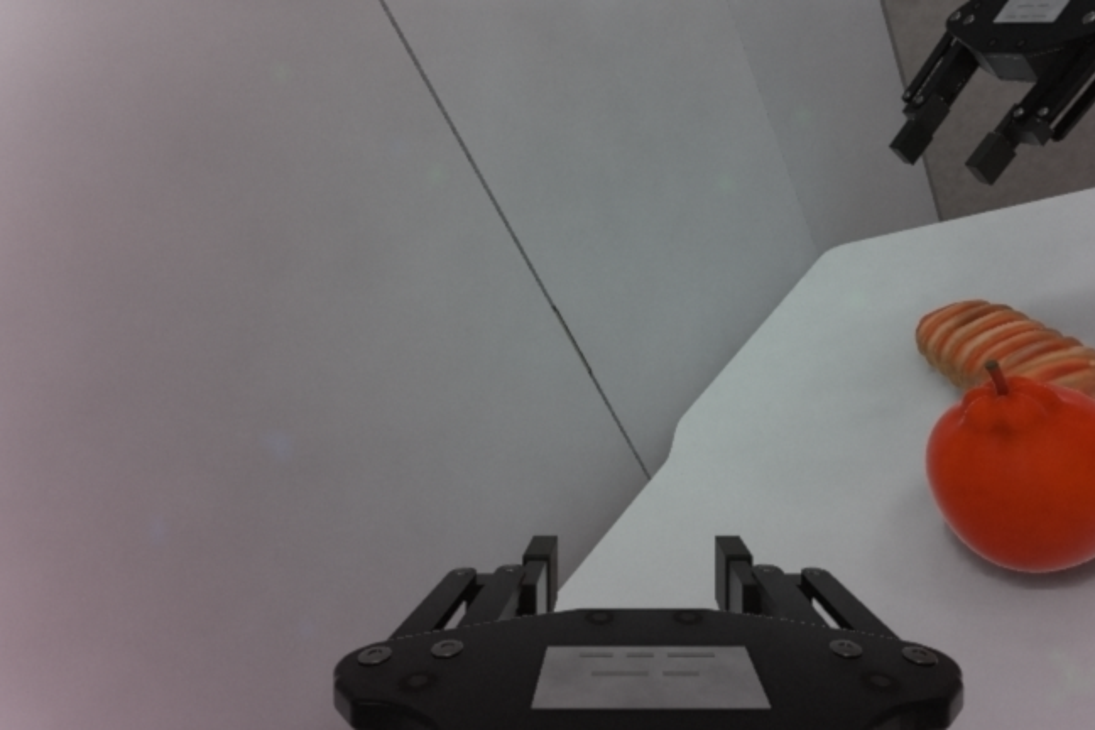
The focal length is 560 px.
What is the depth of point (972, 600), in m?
0.247
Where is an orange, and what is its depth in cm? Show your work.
Pixel: (1024, 455)
Edges: (996, 564), (1063, 387)
Span in the image = sqrt((1063 - 996)^2 + (564 - 387)^2) = 189 px
Actual span ≈ 8.1 cm
Depth = focal length * actual span / span in the image = 560 * 8.1 / 189 = 24.0 cm
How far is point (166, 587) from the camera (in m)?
0.265
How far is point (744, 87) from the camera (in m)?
0.622
